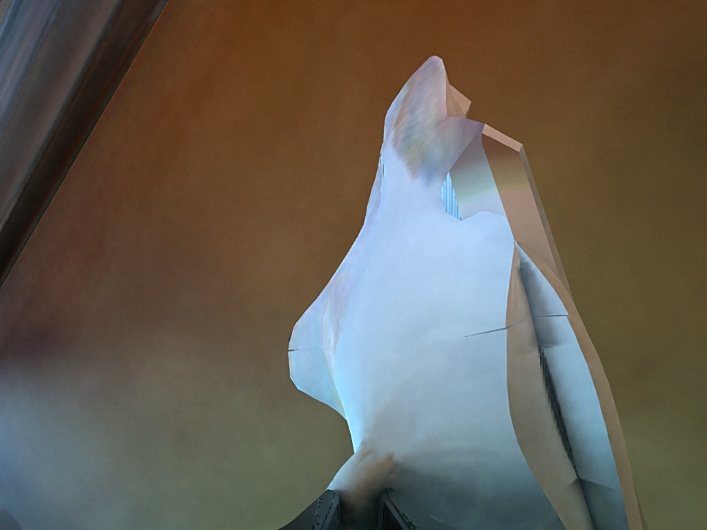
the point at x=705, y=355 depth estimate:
8.0 inches
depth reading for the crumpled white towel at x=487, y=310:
3.1 inches
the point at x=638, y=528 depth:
2.9 inches
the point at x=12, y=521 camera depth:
20.6 inches
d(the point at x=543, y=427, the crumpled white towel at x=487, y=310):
1.1 inches
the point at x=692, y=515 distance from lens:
8.3 inches
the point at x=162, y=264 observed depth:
14.2 inches
